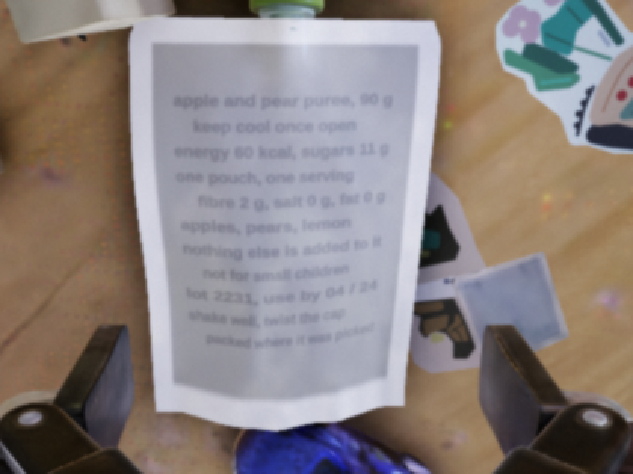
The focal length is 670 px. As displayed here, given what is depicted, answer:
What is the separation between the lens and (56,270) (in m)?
0.203

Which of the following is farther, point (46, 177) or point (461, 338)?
point (461, 338)

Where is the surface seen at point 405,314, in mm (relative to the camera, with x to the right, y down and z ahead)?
(26, 23, 198)

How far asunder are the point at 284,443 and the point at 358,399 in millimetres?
28

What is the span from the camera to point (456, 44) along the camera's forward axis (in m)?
0.187

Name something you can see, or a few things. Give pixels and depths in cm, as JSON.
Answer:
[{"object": "food pouch", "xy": [278, 101], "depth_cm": 17.2}]

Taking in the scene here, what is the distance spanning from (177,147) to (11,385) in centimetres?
10.4

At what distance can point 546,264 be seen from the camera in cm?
20.9

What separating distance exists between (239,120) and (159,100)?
0.070ft

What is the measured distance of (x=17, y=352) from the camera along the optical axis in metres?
0.212

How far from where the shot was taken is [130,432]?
0.730 feet

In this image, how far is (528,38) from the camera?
0.616 feet

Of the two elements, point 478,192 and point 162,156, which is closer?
point 162,156

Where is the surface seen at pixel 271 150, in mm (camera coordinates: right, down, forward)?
(-12, -22, 174)

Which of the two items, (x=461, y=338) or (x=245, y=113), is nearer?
(x=245, y=113)

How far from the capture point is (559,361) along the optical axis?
0.722 ft

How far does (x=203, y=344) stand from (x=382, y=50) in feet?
0.306

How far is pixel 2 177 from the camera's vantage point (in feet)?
0.635
